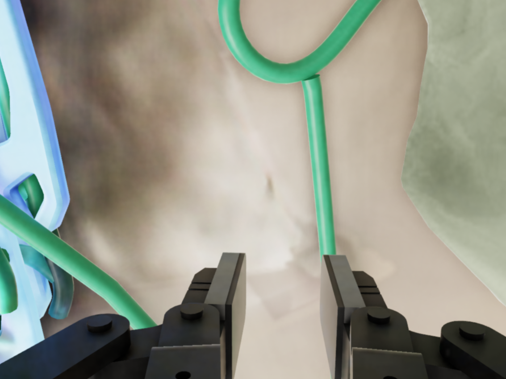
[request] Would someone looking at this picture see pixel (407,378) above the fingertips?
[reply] no
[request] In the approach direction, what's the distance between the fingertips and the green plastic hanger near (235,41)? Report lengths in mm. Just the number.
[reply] 39
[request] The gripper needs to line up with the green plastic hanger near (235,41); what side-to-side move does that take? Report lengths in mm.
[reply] 16 to the left
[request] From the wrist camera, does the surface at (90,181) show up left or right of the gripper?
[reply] left
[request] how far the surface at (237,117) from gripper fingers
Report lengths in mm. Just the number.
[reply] 89
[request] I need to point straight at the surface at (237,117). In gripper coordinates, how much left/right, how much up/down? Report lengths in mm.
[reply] 19 to the left; 44 up
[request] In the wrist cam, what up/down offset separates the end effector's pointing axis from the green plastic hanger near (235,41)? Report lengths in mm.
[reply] 73 up
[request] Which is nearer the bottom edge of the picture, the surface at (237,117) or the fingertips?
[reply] the fingertips
